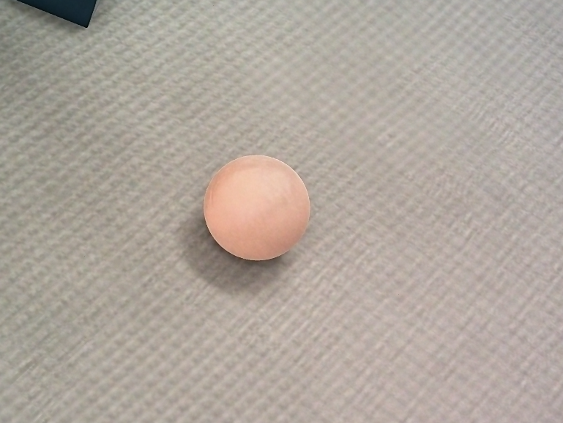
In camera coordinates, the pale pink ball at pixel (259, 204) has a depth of 4 ft.
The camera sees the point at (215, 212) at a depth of 4 ft.
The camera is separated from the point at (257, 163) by 4 ft.
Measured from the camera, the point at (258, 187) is 4 ft away.
